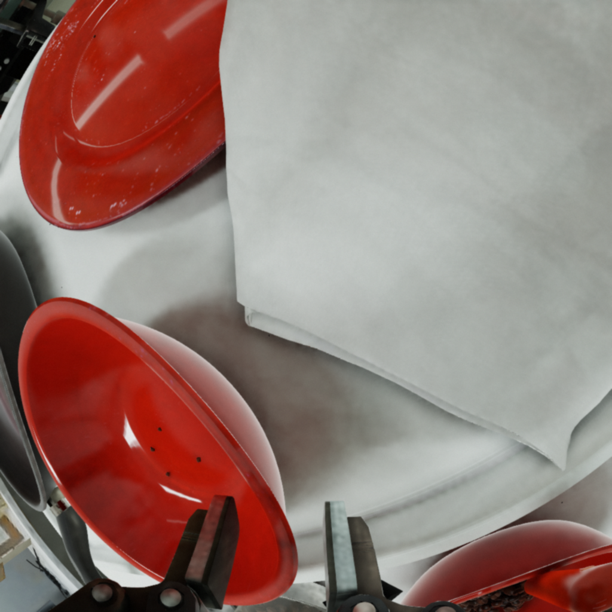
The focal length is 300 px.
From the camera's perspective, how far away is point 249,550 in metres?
0.11

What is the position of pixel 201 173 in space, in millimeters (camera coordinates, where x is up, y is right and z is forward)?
(60, -47, 121)

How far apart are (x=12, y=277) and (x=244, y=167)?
0.20m

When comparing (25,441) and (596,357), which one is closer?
(596,357)

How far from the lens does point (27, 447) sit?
0.400ft

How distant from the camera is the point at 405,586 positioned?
13.5 centimetres

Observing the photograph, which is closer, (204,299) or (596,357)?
(596,357)

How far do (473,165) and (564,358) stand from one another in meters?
0.07

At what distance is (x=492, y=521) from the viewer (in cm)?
8.3

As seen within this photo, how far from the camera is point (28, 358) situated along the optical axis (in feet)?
0.33

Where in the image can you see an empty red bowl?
(194, 440)

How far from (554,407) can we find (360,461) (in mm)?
88

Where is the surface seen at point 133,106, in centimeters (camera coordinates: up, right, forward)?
(11.0, -9.5, 12.1)

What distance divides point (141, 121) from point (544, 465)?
250 millimetres

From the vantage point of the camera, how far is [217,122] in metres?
0.10

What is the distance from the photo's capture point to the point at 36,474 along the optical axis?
128mm

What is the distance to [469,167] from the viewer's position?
0.06m

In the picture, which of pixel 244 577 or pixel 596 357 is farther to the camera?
pixel 244 577
